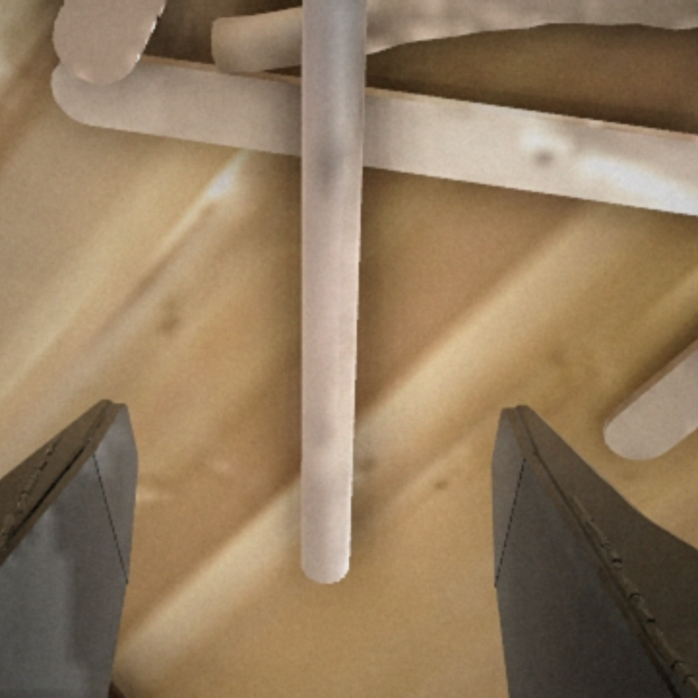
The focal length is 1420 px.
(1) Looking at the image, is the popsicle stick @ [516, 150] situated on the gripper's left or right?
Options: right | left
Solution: right
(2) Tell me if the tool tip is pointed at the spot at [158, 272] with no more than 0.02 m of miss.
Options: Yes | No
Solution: No
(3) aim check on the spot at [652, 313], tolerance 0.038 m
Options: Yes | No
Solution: No
